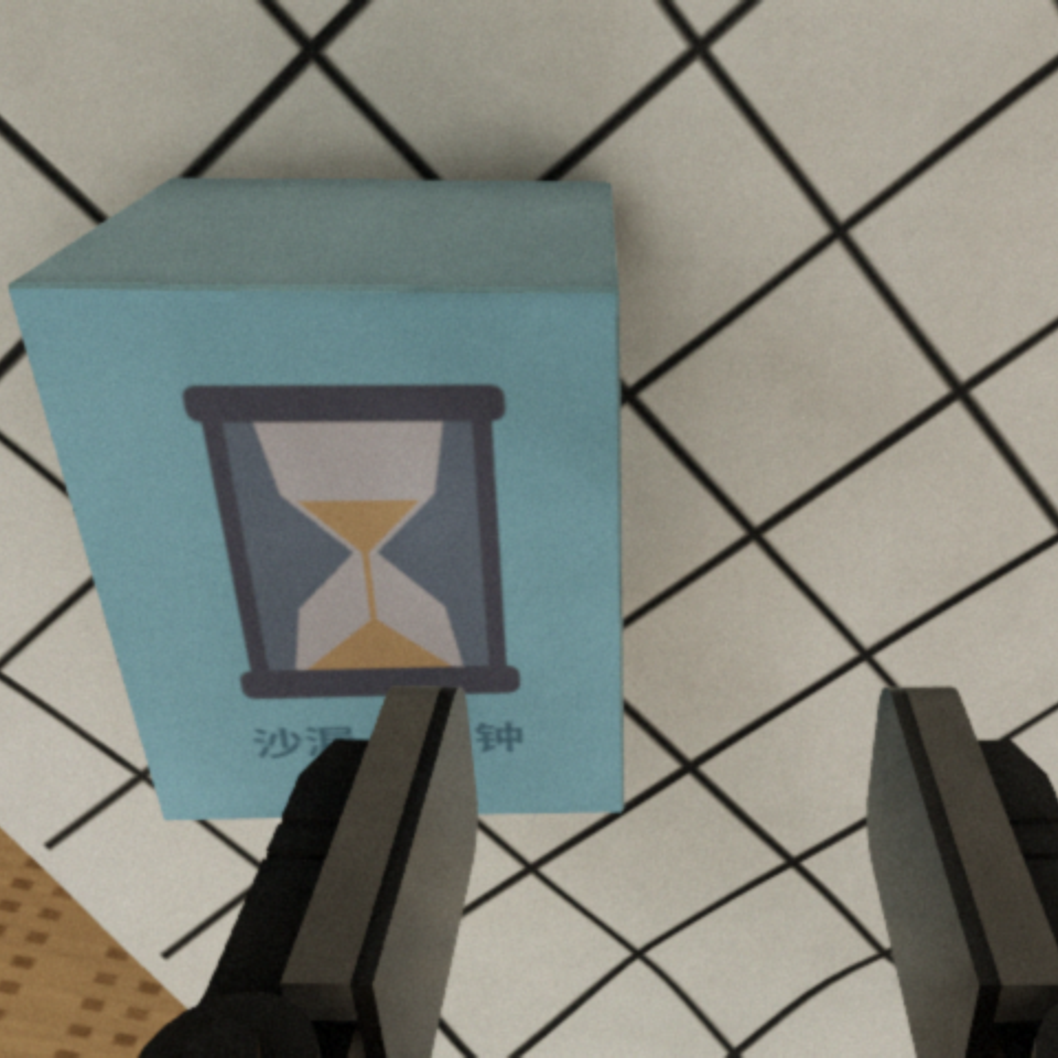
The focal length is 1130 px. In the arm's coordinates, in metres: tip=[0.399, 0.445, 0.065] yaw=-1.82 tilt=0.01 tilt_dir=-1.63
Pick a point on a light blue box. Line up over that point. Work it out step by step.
Light blue box: pixel (448, 481)
Going straight down, the gripper lands at: (661, 384)
Offset right in the picture ≈ -0.028 m
Offset up in the picture ≈ 0.012 m, ignoring height (the point only appears below the landing spot because of the viewpoint)
Picture right, in the arm's axes = (cos(yaw), sin(yaw)) = (cos(-1.82), sin(-1.82)) = (-0.247, -0.969)
Picture up, in the arm's axes = (-sin(yaw), cos(yaw)) = (0.969, -0.247)
Move = offset right * picture right + offset up * picture up = -0.028 * (-0.247, -0.969) + 0.012 * (0.969, -0.247) = (0.019, 0.024) m
Target = tip + move = (0.399, 0.445) + (0.019, 0.024) = (0.418, 0.469) m
Length of the move = sqrt(0.019^2 + 0.024^2) = 0.031 m
Lined up to begin with (within 0.02 m)? 0.031 >= 0.02, so no
